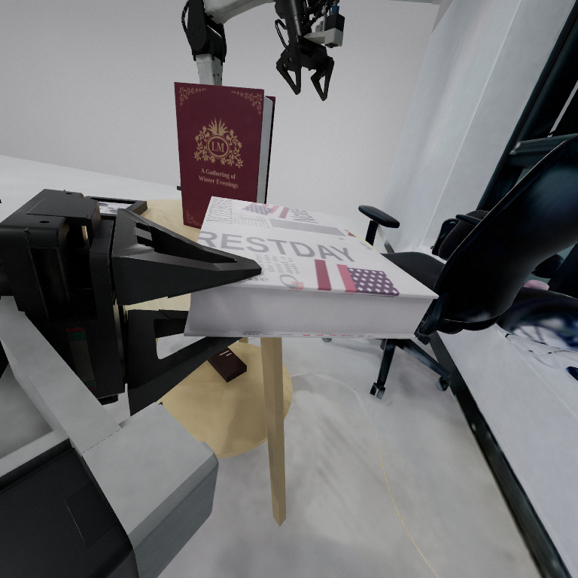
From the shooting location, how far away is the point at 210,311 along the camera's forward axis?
0.483 ft

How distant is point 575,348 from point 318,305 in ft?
3.960

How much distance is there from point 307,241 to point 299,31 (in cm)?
64.4

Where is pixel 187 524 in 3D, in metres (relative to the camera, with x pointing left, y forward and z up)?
(0.026, 0.064, -0.061)

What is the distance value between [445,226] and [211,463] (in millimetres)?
2031

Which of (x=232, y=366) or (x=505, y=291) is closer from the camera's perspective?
(x=232, y=366)

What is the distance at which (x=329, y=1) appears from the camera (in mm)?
511

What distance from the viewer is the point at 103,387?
107 millimetres

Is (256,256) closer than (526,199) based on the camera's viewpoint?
Yes

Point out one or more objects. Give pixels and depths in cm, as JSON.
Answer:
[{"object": "thick white book", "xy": [307, 260], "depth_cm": 18.7}, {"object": "dark red hardcover book", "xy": [238, 119], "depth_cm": 37.1}]

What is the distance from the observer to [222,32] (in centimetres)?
68.6

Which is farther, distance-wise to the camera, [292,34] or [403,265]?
[403,265]

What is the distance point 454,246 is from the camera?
5.138 feet

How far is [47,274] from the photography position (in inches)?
3.29

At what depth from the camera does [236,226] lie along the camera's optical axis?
0.767 ft

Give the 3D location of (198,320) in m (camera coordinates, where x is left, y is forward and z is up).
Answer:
(0.055, 0.149, -0.019)

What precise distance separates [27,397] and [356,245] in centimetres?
24.2

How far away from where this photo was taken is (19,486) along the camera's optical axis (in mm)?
52
